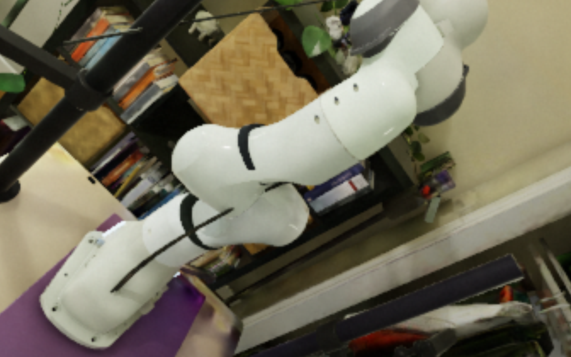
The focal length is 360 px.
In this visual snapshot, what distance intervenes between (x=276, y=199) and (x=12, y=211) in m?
0.470

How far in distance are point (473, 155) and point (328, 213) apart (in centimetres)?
69.5

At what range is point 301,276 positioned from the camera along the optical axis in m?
1.971

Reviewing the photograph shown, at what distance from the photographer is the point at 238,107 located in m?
1.056

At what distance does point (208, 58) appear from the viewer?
3.328 ft

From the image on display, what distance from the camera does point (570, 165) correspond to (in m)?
1.224

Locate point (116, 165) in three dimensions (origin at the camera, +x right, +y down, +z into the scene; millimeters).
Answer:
(-660, -55, 1504)

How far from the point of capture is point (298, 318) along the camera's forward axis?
1.807 m

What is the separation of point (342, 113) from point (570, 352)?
168.3 centimetres

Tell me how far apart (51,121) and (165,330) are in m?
0.456

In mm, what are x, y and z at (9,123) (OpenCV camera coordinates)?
(-1067, -222, 1518)

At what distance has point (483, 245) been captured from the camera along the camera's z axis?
1359 mm

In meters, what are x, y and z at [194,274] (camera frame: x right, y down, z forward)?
(-0.211, 0.231, 0.898)

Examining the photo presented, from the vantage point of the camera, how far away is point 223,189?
0.521m

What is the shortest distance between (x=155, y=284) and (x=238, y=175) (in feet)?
0.970

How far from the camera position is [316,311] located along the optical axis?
5.754 feet

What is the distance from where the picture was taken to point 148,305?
67.9 cm
